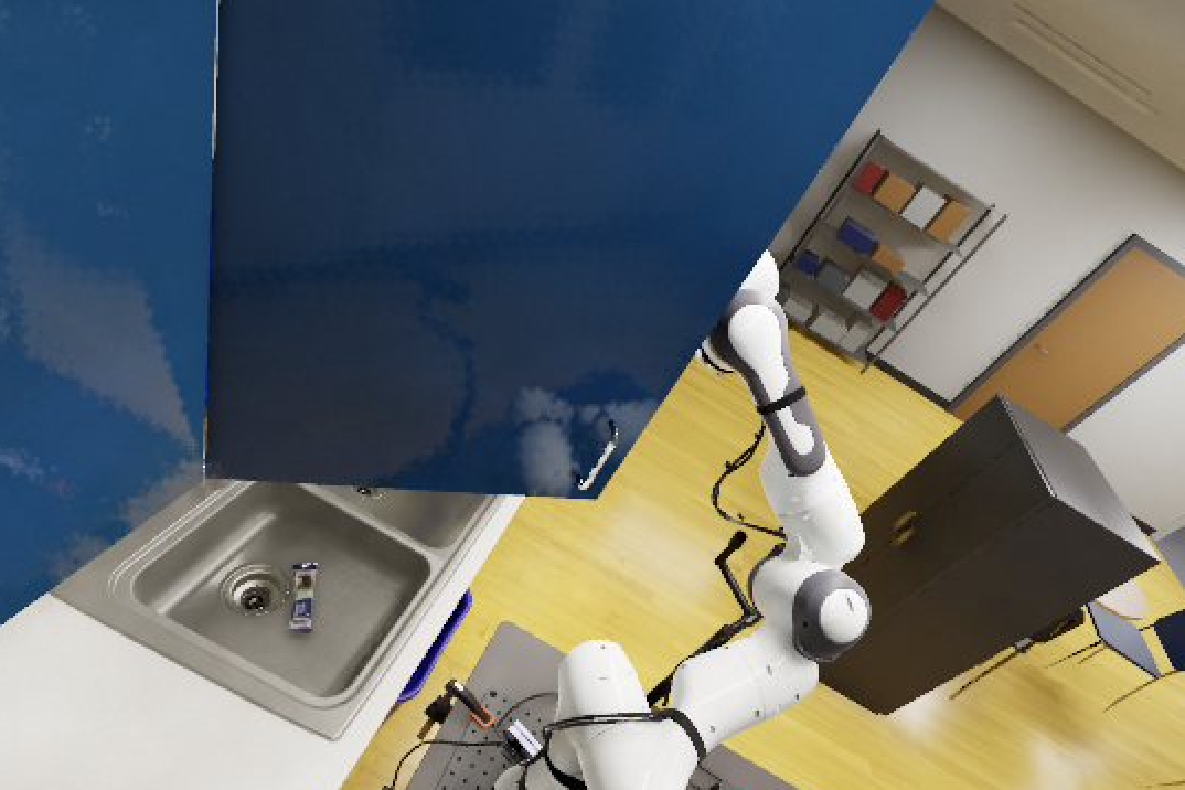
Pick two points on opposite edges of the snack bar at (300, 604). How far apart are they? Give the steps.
Physical size ≈ 14.9 cm
Edges: (298, 630), (304, 562)
Size in pixels = √((304 − 298)² + (630 − 562)²) = 68 px
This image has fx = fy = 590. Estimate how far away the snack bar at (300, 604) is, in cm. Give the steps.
Depth = focal length × physical size / size in pixels = 590 × 14.9 / 68 = 129.3 cm
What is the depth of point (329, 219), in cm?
44.3
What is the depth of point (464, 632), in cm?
214.0
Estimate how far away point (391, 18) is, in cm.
36.5
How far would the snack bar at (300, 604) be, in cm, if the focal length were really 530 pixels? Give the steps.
Depth = focal length × physical size / size in pixels = 530 × 14.9 / 68 = 116.1 cm
